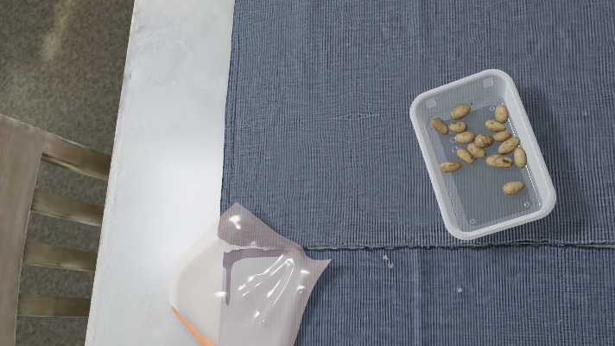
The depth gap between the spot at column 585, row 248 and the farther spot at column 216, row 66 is 0.179 metres.
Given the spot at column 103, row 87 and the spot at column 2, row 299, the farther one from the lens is the spot at column 103, row 87.
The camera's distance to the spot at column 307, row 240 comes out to 0.713 metres.
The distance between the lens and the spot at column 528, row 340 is 0.624 metres.
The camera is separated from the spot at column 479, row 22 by 0.714 metres.
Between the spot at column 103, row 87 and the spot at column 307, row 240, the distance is 1.248 metres.
